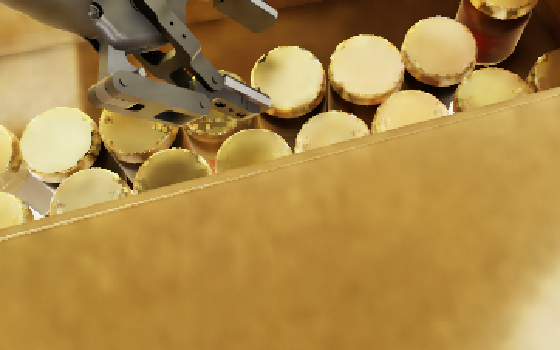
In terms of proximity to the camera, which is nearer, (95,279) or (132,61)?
(95,279)

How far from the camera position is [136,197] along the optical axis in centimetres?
20.8

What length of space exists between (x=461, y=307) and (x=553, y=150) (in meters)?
0.062

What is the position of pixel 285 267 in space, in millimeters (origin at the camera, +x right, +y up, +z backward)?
(2, -30, -211)

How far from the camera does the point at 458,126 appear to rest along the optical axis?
0.691 ft

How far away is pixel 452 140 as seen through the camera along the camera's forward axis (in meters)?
0.211

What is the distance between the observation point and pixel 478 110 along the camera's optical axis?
21.3 cm

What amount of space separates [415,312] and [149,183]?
0.222 m

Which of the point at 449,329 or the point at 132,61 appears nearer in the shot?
the point at 449,329

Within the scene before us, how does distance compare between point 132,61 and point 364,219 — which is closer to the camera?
point 364,219

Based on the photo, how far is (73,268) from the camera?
206 millimetres

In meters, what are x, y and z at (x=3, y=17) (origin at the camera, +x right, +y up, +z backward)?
(-0.214, 0.122, -0.485)

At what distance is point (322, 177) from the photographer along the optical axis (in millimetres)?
209

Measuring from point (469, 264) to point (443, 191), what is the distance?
26mm

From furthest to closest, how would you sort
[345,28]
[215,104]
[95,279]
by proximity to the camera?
[345,28], [215,104], [95,279]

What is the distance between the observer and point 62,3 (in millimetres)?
290

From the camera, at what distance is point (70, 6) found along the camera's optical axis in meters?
0.292

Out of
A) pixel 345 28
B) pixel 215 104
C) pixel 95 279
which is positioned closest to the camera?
pixel 95 279

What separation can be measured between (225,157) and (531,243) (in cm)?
22.0

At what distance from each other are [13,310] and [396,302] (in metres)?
0.124

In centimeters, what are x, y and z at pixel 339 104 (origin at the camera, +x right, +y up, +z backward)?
(4.1, 4.9, -43.0)

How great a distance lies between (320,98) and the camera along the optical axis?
416 mm
